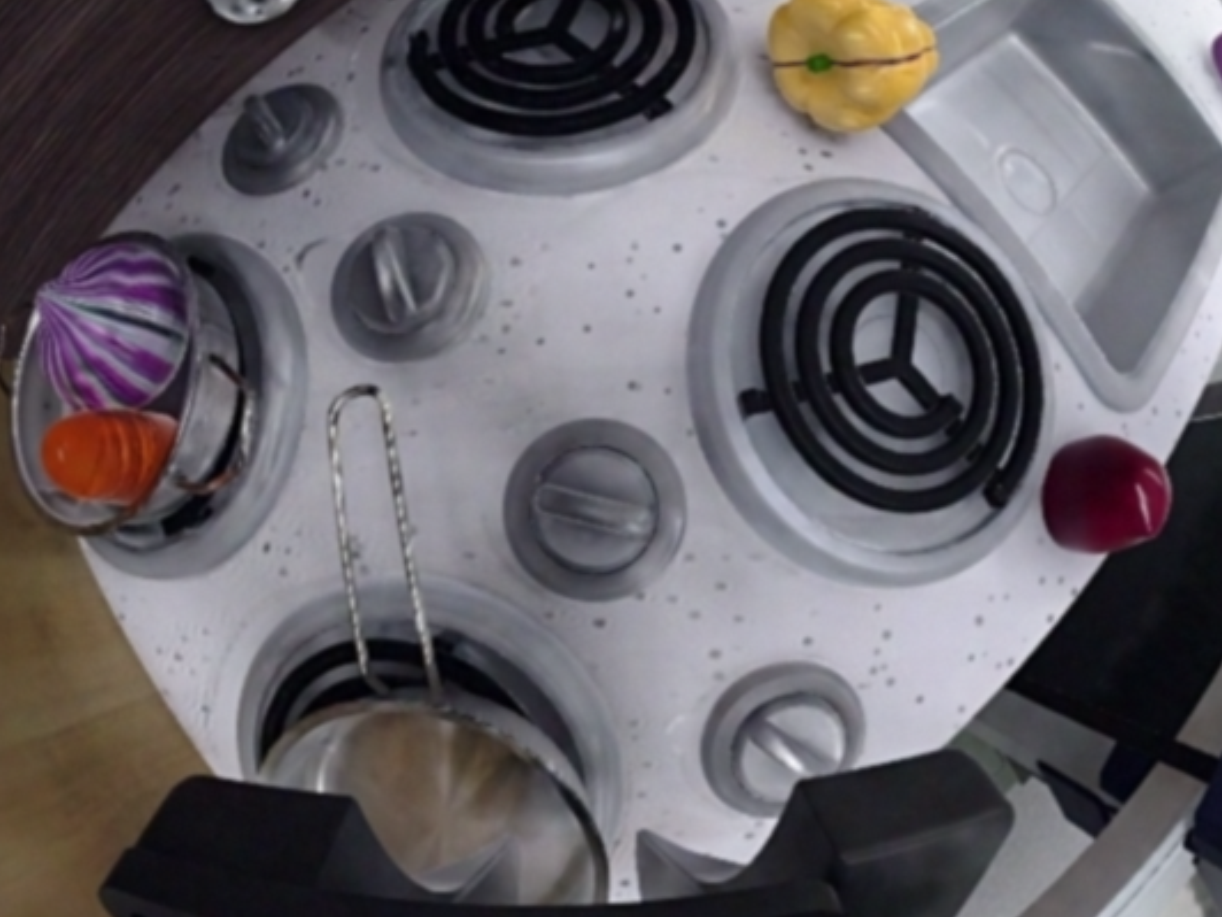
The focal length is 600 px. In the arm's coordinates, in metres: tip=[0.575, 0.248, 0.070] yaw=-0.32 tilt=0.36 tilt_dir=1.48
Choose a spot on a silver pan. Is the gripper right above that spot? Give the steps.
Silver pan: pixel (426, 791)
Going straight down, the gripper lands at: (580, 822)
Gap right in the picture: about -0.045 m
Gap up in the picture: about 0.008 m
Picture right, in the arm's axes = (cos(yaw), sin(yaw)) = (cos(-0.32), sin(-0.32)) = (0.949, -0.315)
Picture up, in the arm's axes = (-sin(yaw), cos(yaw)) = (0.315, 0.949)
Move = gap right * picture right + gap up * picture up = -0.045 * (0.949, -0.315) + 0.008 * (0.315, 0.949) = (-0.040, 0.022) m
Target = tip + move = (0.575, 0.248) + (-0.040, 0.022) = (0.535, 0.270) m
Length of the move = sqrt((-0.040)^2 + 0.022^2) = 0.046 m
Lined up (within 0.02 m)? 0.046 >= 0.02, so no
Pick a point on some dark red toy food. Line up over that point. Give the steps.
Dark red toy food: pixel (1092, 506)
Going straight down, the gripper lands at: (580, 822)
Gap right in the picture: about 0.165 m
Gap up in the picture: about 0.080 m
Picture right, in the arm's axes = (cos(yaw), sin(yaw)) = (cos(-0.32), sin(-0.32)) = (0.949, -0.315)
Picture up, in the arm's axes = (-sin(yaw), cos(yaw)) = (0.315, 0.949)
Move = gap right * picture right + gap up * picture up = 0.165 * (0.949, -0.315) + 0.080 * (0.315, 0.949) = (0.182, 0.024) m
Target = tip + move = (0.575, 0.248) + (0.182, 0.024) = (0.757, 0.272) m
Length of the move = sqrt(0.182^2 + 0.024^2) = 0.184 m
Already lined up (within 0.02 m)? 0.184 >= 0.02, so no
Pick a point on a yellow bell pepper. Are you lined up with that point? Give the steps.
Yellow bell pepper: pixel (818, 42)
Going straight down, the gripper lands at: (580, 822)
Gap right in the picture: about 0.087 m
Gap up in the picture: about 0.229 m
Picture right, in the arm's axes = (cos(yaw), sin(yaw)) = (cos(-0.32), sin(-0.32)) = (0.949, -0.315)
Picture up, in the arm's axes = (-sin(yaw), cos(yaw)) = (0.315, 0.949)
Move = gap right * picture right + gap up * picture up = 0.087 * (0.949, -0.315) + 0.229 * (0.315, 0.949) = (0.155, 0.190) m
Target = tip + move = (0.575, 0.248) + (0.155, 0.190) = (0.730, 0.438) m
Length of the move = sqrt(0.155^2 + 0.190^2) = 0.245 m
Lined up (within 0.02 m)? 0.245 >= 0.02, so no
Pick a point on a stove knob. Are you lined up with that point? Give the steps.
Stove knob: pixel (393, 286)
Going straight down, the gripper lands at: (580, 822)
Gap right in the picture: about -0.047 m
Gap up in the picture: about 0.156 m
Picture right, in the arm's axes = (cos(yaw), sin(yaw)) = (cos(-0.32), sin(-0.32)) = (0.949, -0.315)
Picture up, in the arm's axes = (-sin(yaw), cos(yaw)) = (0.315, 0.949)
Move = gap right * picture right + gap up * picture up = -0.047 * (0.949, -0.315) + 0.156 * (0.315, 0.949) = (0.005, 0.163) m
Target = tip + move = (0.575, 0.248) + (0.005, 0.163) = (0.580, 0.411) m
Length of the move = sqrt(0.005^2 + 0.163^2) = 0.163 m
Lined up (within 0.02 m)? 0.163 >= 0.02, so no
